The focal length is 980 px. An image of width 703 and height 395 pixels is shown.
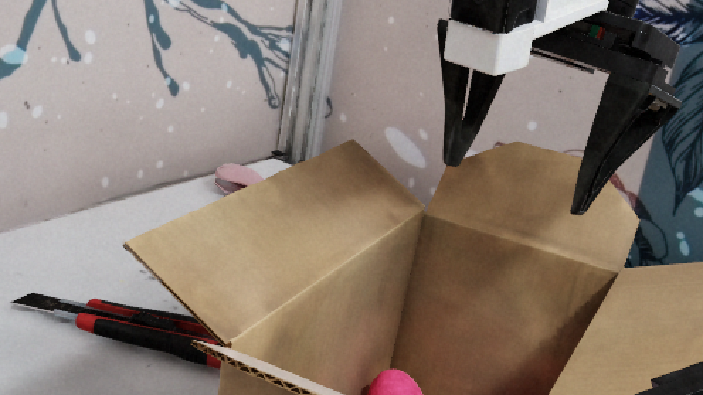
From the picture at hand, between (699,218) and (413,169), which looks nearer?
(699,218)

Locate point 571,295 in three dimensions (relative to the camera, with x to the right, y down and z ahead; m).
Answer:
(0.131, 0.058, 0.587)

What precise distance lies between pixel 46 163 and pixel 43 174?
0.037 ft

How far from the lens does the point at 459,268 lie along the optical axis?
61.3 centimetres

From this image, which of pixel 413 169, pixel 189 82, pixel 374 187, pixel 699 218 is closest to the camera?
pixel 374 187

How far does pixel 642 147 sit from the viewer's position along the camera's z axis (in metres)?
0.99

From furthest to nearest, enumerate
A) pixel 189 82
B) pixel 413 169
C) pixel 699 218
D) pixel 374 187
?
pixel 413 169
pixel 189 82
pixel 699 218
pixel 374 187

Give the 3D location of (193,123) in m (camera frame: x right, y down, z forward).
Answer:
(-0.177, -0.083, 1.096)

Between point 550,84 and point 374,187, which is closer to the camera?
point 374,187

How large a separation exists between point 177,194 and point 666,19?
20.28 inches

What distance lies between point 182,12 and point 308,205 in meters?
0.55

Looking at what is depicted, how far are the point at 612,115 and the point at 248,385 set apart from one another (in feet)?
0.72

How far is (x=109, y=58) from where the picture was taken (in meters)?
0.97

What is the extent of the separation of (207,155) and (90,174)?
0.18 m

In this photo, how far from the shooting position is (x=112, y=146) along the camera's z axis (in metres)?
1.00

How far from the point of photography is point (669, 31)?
0.95 meters

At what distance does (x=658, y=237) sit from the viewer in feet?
3.29

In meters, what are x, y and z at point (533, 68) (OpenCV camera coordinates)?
(0.192, -0.136, 1.035)

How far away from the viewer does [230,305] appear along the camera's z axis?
1.427ft

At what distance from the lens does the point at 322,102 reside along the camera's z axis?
3.993 feet

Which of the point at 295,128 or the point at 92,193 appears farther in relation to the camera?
the point at 295,128

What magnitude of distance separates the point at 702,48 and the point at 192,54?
0.52 metres

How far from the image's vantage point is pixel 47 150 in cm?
93.5
